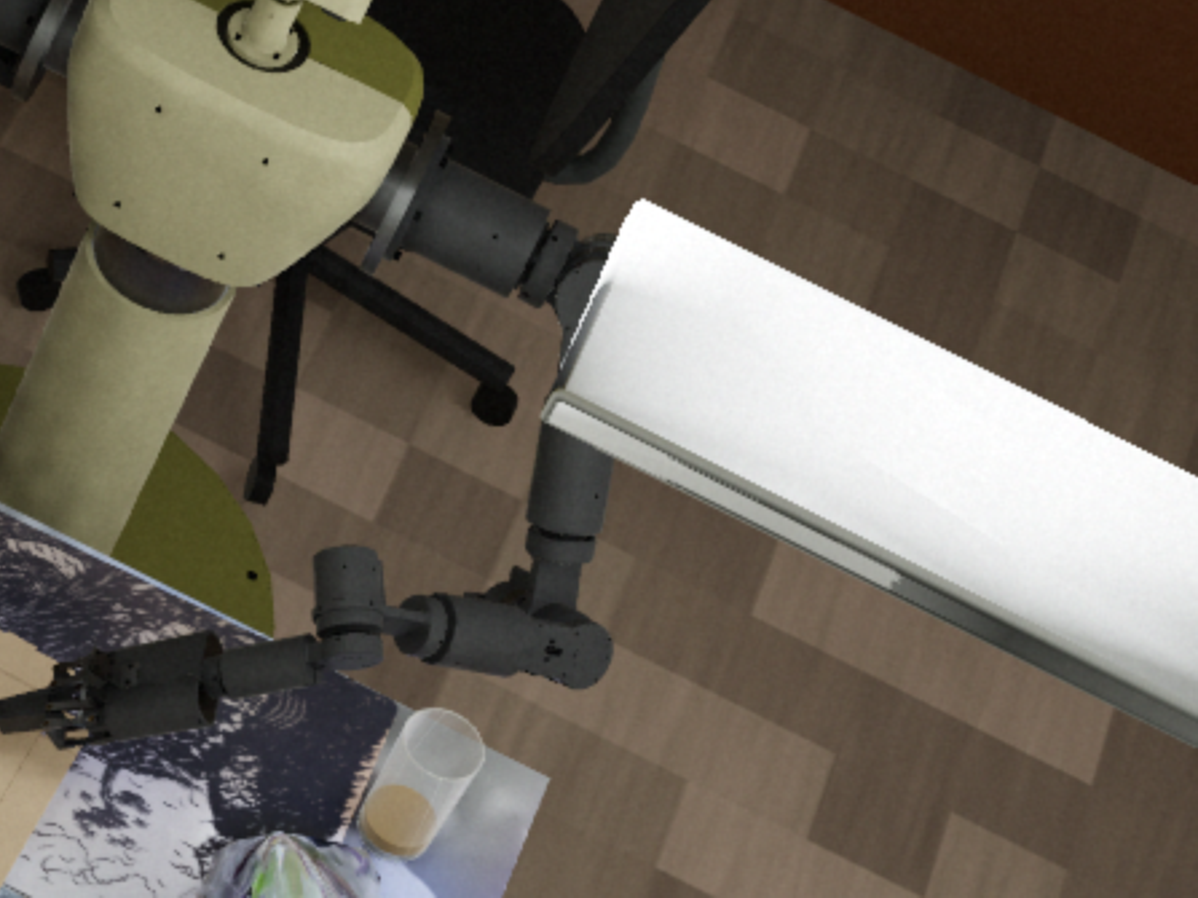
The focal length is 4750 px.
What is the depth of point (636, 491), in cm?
595.8
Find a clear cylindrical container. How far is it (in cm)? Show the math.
Position in the image: (395, 826)
Opposite edges: (383, 859), (458, 716)
Size in pixels = sqrt((458 - 383)^2 + (859 - 716)^2) = 161 px
Physical size ≈ 16.2 cm
Depth = focal length * physical size / size in pixels = 4750 * 16.2 / 161 = 478.0 cm
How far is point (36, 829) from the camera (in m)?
4.436
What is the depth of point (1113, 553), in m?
2.936
